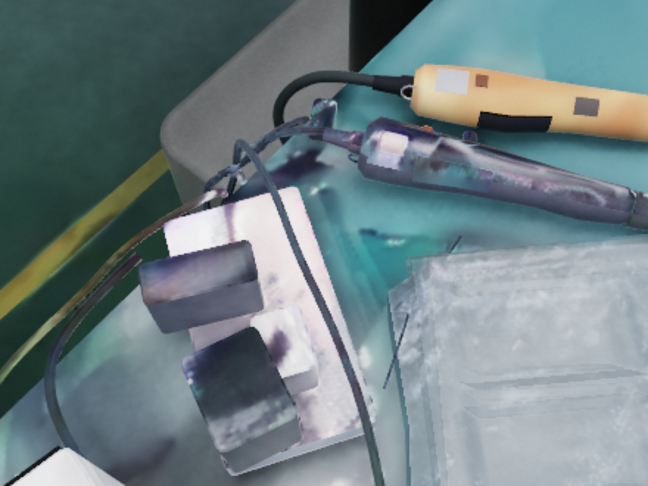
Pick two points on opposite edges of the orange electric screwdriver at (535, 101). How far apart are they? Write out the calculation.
Physical size ≈ 3.9 cm
Endpoints: (530, 132), (539, 79)
Size in pixels = √((539 − 530)² + (132 − 79)²) = 54 px
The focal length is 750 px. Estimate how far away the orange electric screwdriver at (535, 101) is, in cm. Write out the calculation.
Distance from the camera = focal length × physical size ÷ size in pixels = 750 × 3.9 ÷ 54 = 54.2 cm
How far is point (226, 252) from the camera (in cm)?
44.4
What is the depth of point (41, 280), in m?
1.324
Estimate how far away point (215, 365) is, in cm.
40.3
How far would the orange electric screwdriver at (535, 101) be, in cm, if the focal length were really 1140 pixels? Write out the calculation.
Distance from the camera = focal length × physical size ÷ size in pixels = 1140 × 3.9 ÷ 54 = 82.3 cm
